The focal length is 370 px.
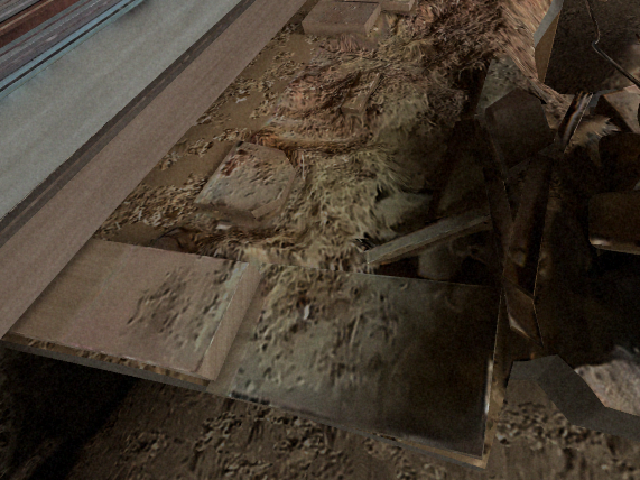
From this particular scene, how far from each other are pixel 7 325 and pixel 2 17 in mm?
427

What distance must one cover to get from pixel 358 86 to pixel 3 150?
47.9 centimetres

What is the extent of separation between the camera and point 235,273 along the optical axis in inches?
19.13

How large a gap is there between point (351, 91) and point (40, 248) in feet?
1.593

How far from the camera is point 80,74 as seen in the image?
0.514 m

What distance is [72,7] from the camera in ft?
1.907

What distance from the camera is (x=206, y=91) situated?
68.5 cm

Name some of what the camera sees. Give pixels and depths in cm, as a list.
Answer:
- wood block (163, 326): 48.0 cm

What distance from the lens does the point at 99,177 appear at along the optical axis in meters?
0.572

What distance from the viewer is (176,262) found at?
522mm

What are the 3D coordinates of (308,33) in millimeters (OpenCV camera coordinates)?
(-13, -480, 821)

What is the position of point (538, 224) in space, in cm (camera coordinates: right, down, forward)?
(25.7, -1.8, 38.5)

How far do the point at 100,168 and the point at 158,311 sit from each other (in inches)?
8.65

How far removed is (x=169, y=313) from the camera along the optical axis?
1.594ft

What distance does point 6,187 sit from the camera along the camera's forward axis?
0.492 m
